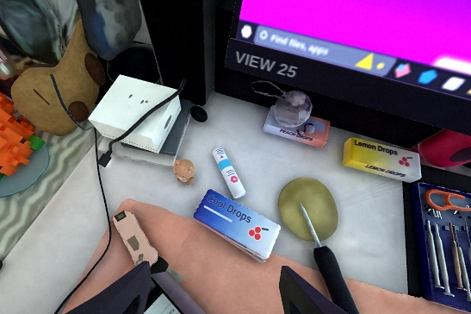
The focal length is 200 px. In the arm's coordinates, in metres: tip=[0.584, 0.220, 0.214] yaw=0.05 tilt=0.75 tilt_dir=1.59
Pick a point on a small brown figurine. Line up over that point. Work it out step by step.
Small brown figurine: at (182, 172)
Spot straight below the gripper: (212, 266)
Gap right in the image ≈ -0.038 m
Gap up in the image ≈ 0.098 m
Image right, in the arm's axes = (cos(yaw), sin(yaw)) = (cos(0.05), sin(0.05)) = (0.999, 0.050)
Image up, in the arm's axes = (-sin(yaw), cos(yaw)) = (-0.050, 0.999)
Move = gap right × image right + gap up × image up = -0.038 × (0.999, 0.050) + 0.098 × (-0.050, 0.999) = (-0.043, 0.096) m
Goal = tip + move = (0.584, 0.220) + (-0.043, 0.096) = (0.541, 0.316) m
Distance to move = √((-0.043)² + 0.096²) = 0.105 m
Already lined up (within 0.02 m)? 0.105 ≥ 0.02, so no
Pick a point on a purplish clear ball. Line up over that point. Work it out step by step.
Purplish clear ball: at (301, 105)
Spot straight below the gripper: (212, 266)
Gap right in the image ≈ 0.103 m
Gap up in the image ≈ 0.182 m
Image right, in the arm's axes = (cos(yaw), sin(yaw)) = (cos(0.05), sin(0.05)) = (0.999, 0.050)
Image up, in the arm's axes = (-sin(yaw), cos(yaw)) = (-0.050, 0.999)
Move = gap right × image right + gap up × image up = 0.103 × (0.999, 0.050) + 0.182 × (-0.050, 0.999) = (0.094, 0.187) m
Goal = tip + move = (0.584, 0.220) + (0.094, 0.187) = (0.678, 0.407) m
Distance to move = √(0.094² + 0.187²) = 0.209 m
Already lined up (within 0.02 m)? 0.209 ≥ 0.02, so no
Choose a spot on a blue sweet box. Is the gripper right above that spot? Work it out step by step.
Blue sweet box: at (216, 206)
Spot straight below the gripper: (212, 266)
Gap right in the image ≈ 0.002 m
Gap up in the image ≈ 0.060 m
Image right, in the arm's axes = (cos(yaw), sin(yaw)) = (cos(0.05), sin(0.05)) = (0.999, 0.050)
Image up, in the arm's axes = (-sin(yaw), cos(yaw)) = (-0.050, 0.999)
Move = gap right × image right + gap up × image up = 0.002 × (0.999, 0.050) + 0.060 × (-0.050, 0.999) = (-0.001, 0.060) m
Goal = tip + move = (0.584, 0.220) + (-0.001, 0.060) = (0.583, 0.280) m
Distance to move = √((-0.001)² + 0.060²) = 0.060 m
Lined up (within 0.02 m)? 0.060 ≥ 0.02, so no
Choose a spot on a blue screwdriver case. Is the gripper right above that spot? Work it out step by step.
Blue screwdriver case: at (418, 197)
Spot straight below the gripper: (212, 266)
Gap right in the image ≈ 0.247 m
Gap up in the image ≈ 0.084 m
Image right, in the arm's axes = (cos(yaw), sin(yaw)) = (cos(0.05), sin(0.05)) = (0.999, 0.050)
Image up, in the arm's axes = (-sin(yaw), cos(yaw)) = (-0.050, 0.999)
Move = gap right × image right + gap up × image up = 0.247 × (0.999, 0.050) + 0.084 × (-0.050, 0.999) = (0.243, 0.096) m
Goal = tip + move = (0.584, 0.220) + (0.243, 0.096) = (0.827, 0.316) m
Distance to move = √(0.243² + 0.096²) = 0.261 m
Lined up (within 0.02 m)? 0.261 ≥ 0.02, so no
